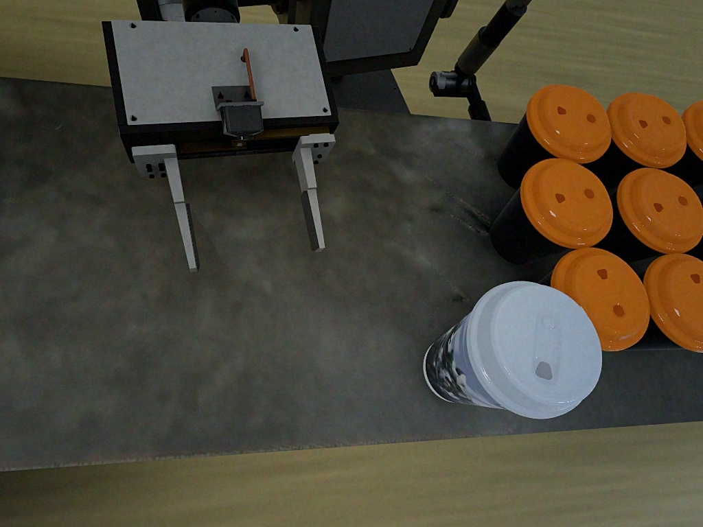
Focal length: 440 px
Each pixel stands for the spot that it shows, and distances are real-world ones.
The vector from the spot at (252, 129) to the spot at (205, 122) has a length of 41 mm.
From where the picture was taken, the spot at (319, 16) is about 837 mm away.
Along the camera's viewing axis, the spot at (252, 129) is 287 mm out.
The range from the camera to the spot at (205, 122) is 304 mm.
